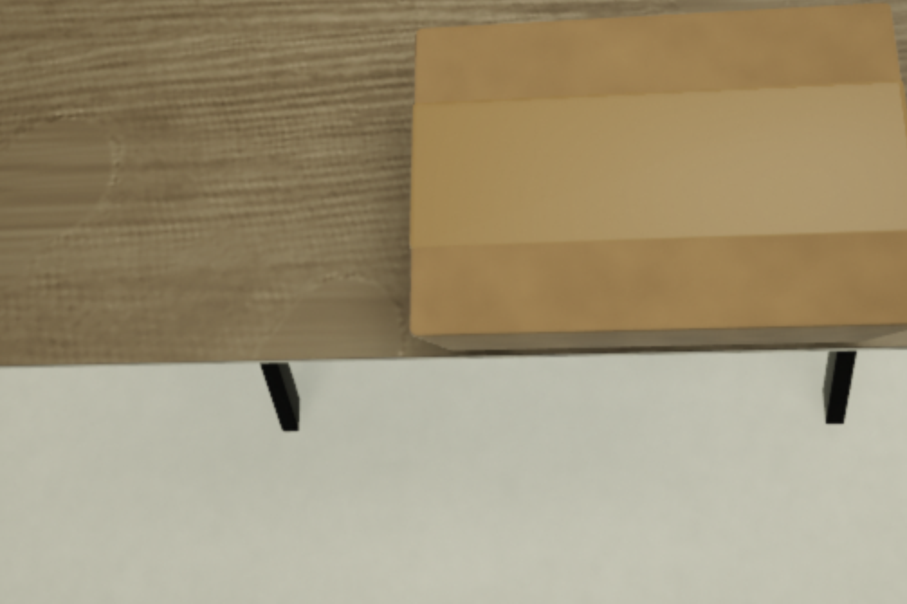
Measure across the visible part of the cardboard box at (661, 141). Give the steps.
Real size ≈ 10.1 cm
Edge pixels: (654, 16), (673, 345)
Size in pixels = √((673 − 654)² + (345 − 16)²) = 330 px
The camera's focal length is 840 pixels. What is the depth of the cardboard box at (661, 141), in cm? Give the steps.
Distance = focal length × real size / size in pixels = 840 × 10.1 / 330 = 25.7 cm
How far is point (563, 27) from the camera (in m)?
0.263
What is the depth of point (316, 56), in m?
0.340
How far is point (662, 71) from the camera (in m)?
0.256
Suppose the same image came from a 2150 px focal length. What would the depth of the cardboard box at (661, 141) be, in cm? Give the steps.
Distance = focal length × real size / size in pixels = 2150 × 10.1 / 330 = 65.8 cm
